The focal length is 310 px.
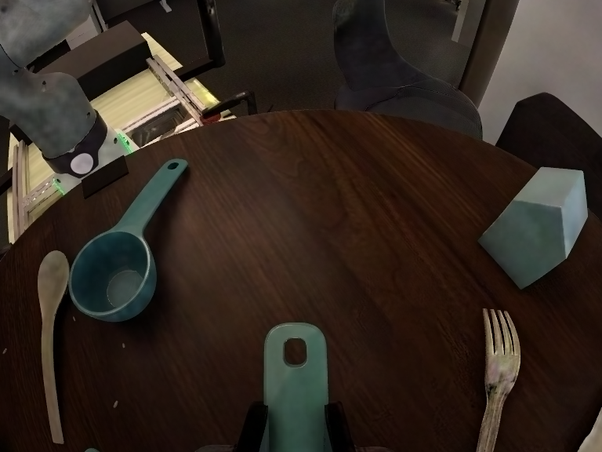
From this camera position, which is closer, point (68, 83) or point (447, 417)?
point (447, 417)

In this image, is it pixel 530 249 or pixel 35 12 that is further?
pixel 35 12

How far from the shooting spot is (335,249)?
0.205 meters

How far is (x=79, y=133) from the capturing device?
35.9cm

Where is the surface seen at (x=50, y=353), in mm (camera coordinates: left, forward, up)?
(176, 155, -89)

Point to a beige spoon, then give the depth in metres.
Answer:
(48,272), 0.191 metres

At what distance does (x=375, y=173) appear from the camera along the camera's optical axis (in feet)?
0.775

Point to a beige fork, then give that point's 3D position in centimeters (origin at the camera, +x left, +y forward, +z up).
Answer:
(500,381), at (-11.9, 14.3, -9.3)

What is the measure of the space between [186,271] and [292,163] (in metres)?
0.115

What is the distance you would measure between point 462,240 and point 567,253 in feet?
0.262

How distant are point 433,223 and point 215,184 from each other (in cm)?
16.7

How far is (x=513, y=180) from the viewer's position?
23.4 centimetres

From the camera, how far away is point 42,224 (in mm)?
220

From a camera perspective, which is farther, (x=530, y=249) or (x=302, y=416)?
(x=530, y=249)

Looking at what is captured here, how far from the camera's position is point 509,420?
0.139 m

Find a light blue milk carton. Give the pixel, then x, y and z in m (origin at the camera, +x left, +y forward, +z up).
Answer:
(536, 249), at (-0.148, 0.156, -0.015)

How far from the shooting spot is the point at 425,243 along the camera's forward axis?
0.672 feet

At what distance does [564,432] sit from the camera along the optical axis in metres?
0.126

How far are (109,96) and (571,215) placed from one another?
0.987 metres

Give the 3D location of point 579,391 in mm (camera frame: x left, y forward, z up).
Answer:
(-204, 139, -121)
